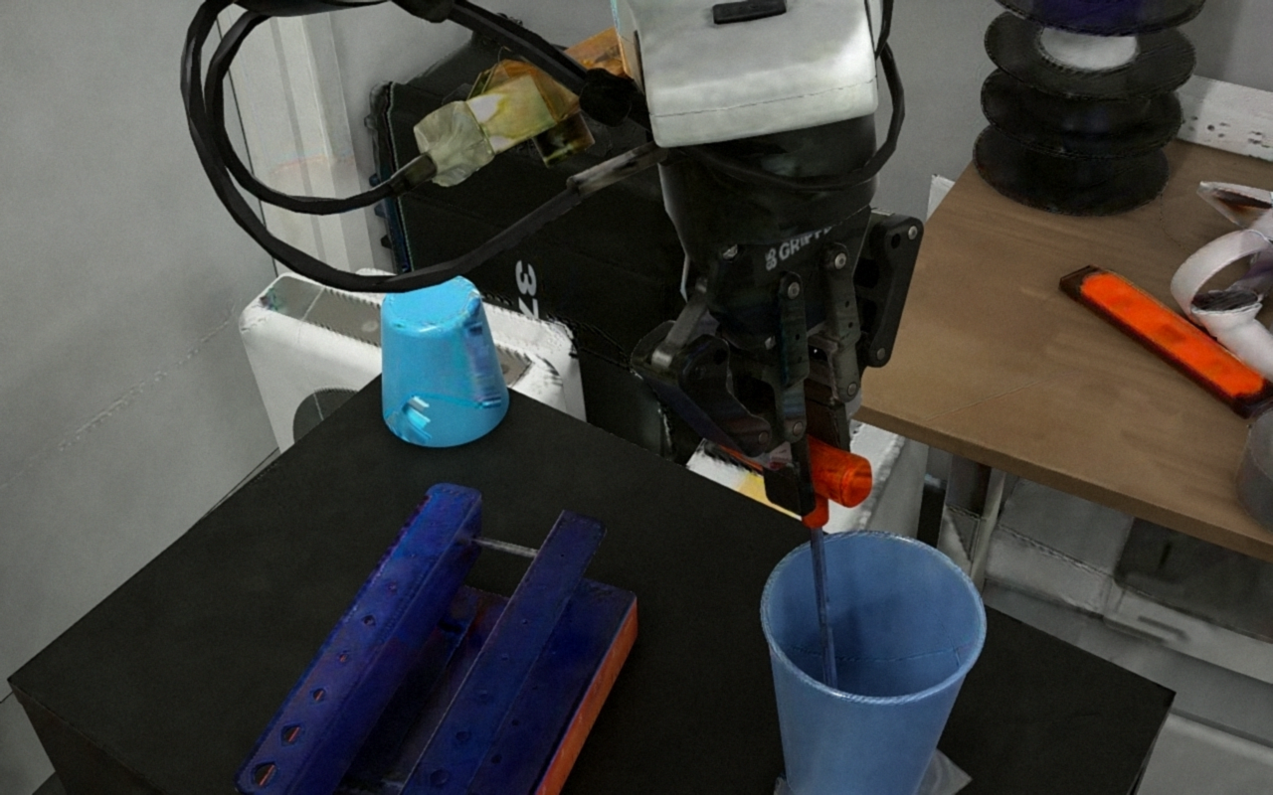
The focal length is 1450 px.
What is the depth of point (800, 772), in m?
0.624
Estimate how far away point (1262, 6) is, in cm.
151.7
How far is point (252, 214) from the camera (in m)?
0.382
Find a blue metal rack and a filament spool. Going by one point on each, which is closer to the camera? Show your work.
Blue metal rack: at (446, 643), depth ≈ 74.8 cm
Filament spool: at (1142, 56), depth ≈ 140.5 cm
Comparison: 74.8 < 140.5
Closer to the camera: blue metal rack
